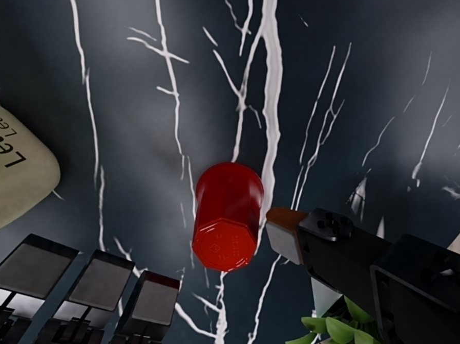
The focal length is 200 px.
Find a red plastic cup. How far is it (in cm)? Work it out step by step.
Location: (218, 197)
Opposite edges: (219, 270), (233, 162)
Size in the image = sqrt((233 - 219)^2 + (270 - 162)^2) = 109 px
Physical size ≈ 9.5 cm
Depth = focal length * physical size / size in the image = 200 * 9.5 / 109 = 17.4 cm
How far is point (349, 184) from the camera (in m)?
0.22
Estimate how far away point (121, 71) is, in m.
0.18
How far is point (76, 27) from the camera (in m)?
0.17
